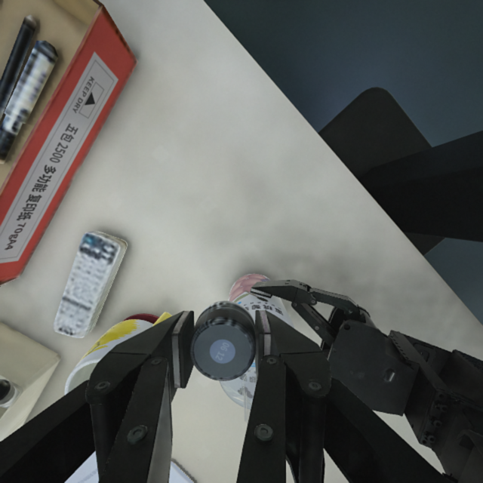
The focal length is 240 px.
Along the approach direction, how far is the black pen at x=19, y=46 past the fingertips? Measure in mm.
181
how far do my fingers have to go to hit the thick pen at x=28, y=79, each way
Measure in mm. Count right and up and forward as positive.
-234, 213, 172
Do you know how far the fingertips are from the white remote control at x=91, y=293? Measure in mm.
251
Gripper-to-black pen at x=19, y=46 alignment offset, please. Measure in mm. Positive means right and up.
-247, 254
